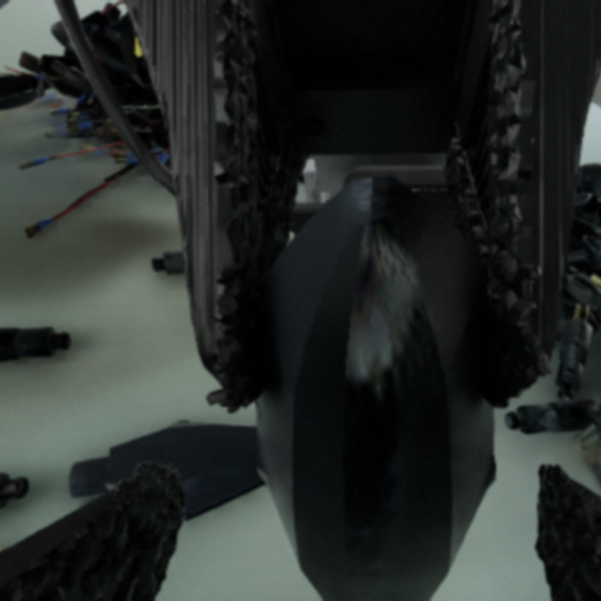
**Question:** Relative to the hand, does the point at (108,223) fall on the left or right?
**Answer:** The lateral correction needed for the point at (108,223) is to the left.

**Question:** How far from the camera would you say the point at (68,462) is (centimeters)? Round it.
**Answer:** From the viewpoint of this photo, the point at (68,462) is 20 cm away.

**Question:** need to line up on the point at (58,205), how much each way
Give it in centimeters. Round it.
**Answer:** The end effector points straight at the point at (58,205) after shifting 24 cm to the left and 2 cm up.

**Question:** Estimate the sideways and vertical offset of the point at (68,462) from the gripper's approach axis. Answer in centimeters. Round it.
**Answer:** To line the gripper up with the point at (68,462) in its own frame, it should move 14 cm to the left and 7 cm down.

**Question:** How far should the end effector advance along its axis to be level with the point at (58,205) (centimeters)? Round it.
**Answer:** For the fingertips to be even with the point at (58,205), the arm must advance 26 cm.

